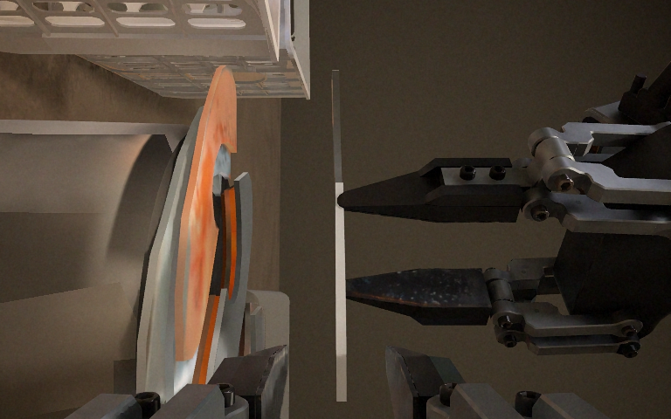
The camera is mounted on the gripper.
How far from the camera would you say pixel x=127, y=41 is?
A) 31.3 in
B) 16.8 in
B)
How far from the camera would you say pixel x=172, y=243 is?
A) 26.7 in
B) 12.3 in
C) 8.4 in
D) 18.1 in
C)
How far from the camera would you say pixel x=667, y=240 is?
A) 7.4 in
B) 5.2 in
A)
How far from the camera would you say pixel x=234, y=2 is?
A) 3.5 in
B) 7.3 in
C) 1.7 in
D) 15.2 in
D)
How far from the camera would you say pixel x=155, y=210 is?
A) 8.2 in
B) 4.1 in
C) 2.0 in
A)
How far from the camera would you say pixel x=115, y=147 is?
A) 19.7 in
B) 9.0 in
B)
